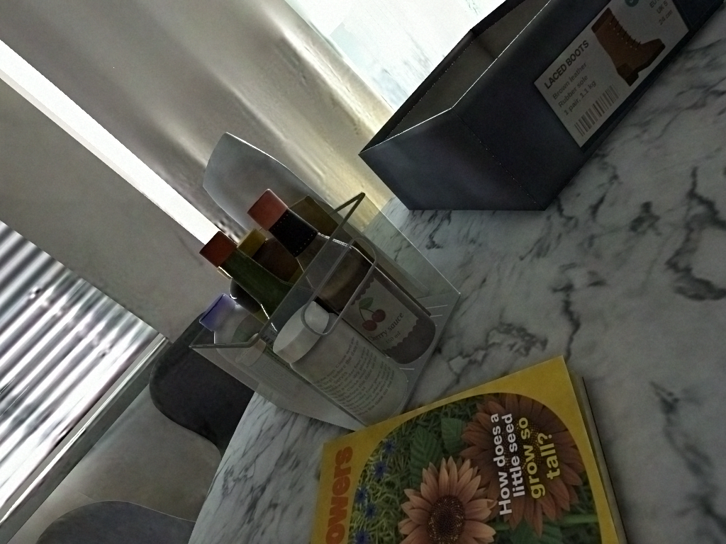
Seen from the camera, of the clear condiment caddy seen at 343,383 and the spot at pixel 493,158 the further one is the spot at pixel 493,158.
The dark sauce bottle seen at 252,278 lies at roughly 33 centimeters from the camera.
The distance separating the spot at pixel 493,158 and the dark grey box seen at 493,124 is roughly 3 centimeters.
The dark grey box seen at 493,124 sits 33 centimeters from the camera.
